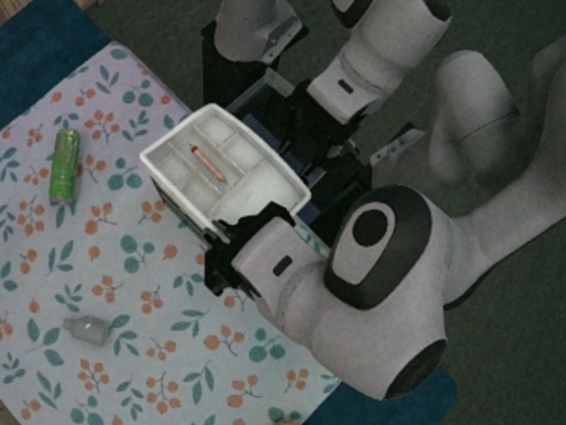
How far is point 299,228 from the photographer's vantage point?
0.822 meters

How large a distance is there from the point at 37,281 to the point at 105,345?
194 mm

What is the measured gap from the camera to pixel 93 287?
0.729 m

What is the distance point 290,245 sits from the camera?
0.367 meters

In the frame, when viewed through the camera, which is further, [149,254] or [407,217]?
[149,254]

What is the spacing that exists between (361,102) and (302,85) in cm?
7.5

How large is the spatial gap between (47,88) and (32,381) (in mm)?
649

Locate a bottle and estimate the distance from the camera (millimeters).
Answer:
(82, 328), 668 millimeters

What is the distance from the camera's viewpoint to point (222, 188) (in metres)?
0.612

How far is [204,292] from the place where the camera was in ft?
2.507

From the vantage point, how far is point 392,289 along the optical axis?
0.977ft

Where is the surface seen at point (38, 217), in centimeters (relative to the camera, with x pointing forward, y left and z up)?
(73.6, 51.3, -1.4)

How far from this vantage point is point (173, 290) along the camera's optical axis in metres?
0.755

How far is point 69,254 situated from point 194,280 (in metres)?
0.268

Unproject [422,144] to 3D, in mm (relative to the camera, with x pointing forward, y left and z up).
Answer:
(653, -239, 115)

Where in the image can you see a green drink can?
(61, 175)

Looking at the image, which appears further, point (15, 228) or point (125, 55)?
point (125, 55)

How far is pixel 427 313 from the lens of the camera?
291 millimetres

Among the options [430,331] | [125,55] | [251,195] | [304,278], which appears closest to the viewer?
[430,331]
